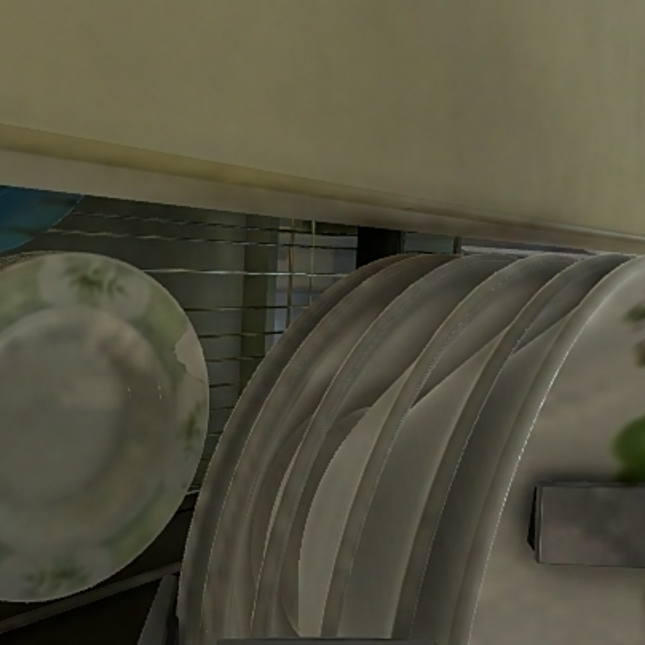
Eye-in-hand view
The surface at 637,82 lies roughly 0.231m from the fingertips.
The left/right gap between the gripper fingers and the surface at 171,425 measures 0.062m to the left.
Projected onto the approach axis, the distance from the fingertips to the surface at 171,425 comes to 0.267m.
